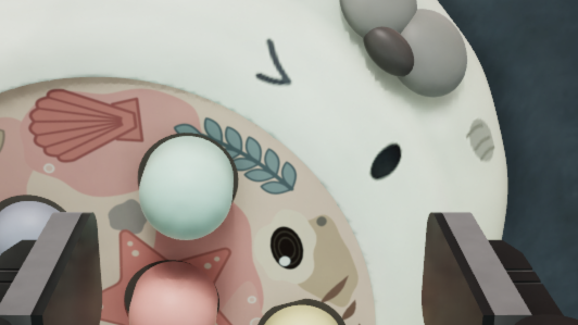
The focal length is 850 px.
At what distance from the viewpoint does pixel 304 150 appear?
0.685ft

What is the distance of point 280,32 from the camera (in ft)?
0.674

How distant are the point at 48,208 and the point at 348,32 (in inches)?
3.45

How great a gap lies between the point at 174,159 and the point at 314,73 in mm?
40

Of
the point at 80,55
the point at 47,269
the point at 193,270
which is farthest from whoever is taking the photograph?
the point at 193,270

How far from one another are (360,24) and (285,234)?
0.056m

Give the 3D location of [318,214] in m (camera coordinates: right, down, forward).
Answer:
(0.008, 0.013, 0.216)

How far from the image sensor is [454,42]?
0.715ft

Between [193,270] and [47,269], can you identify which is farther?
[193,270]

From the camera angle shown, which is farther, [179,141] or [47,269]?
[179,141]

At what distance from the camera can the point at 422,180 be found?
22.1 centimetres

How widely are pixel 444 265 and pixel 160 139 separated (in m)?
0.092

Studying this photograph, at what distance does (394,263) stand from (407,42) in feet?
0.186

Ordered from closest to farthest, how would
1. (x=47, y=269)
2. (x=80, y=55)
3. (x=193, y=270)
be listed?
(x=47, y=269)
(x=80, y=55)
(x=193, y=270)

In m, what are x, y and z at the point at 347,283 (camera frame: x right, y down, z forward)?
(0.015, 0.031, 0.223)

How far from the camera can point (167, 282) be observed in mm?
211

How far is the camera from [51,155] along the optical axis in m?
0.207

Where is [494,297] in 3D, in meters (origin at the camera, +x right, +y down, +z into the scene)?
(0.029, 0.019, 0.120)

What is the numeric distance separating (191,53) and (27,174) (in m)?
0.052

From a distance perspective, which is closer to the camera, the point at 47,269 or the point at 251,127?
the point at 47,269

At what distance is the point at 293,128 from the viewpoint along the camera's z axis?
0.678 ft

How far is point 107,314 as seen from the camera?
22.4cm

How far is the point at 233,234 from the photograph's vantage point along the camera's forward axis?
217 mm
